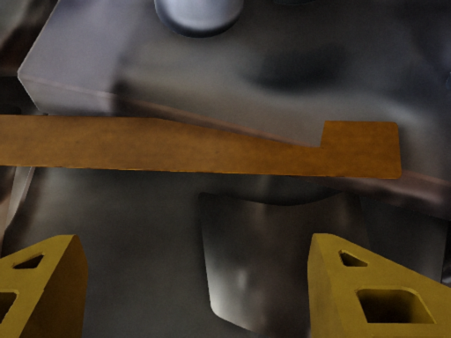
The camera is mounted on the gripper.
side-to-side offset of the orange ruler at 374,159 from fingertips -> 6.5 centimetres to the right
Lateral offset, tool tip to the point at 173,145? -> 1.5 centimetres to the left
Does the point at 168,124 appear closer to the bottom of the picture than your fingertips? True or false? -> false
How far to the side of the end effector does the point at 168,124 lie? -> 1.8 centimetres to the left
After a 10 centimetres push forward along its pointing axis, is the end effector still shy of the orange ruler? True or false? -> false
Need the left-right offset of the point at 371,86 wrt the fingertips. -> 7.0 centimetres to the right
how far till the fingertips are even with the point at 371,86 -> 10.7 centimetres
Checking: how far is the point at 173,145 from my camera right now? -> 20.2 centimetres
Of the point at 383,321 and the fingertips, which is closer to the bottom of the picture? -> the point at 383,321
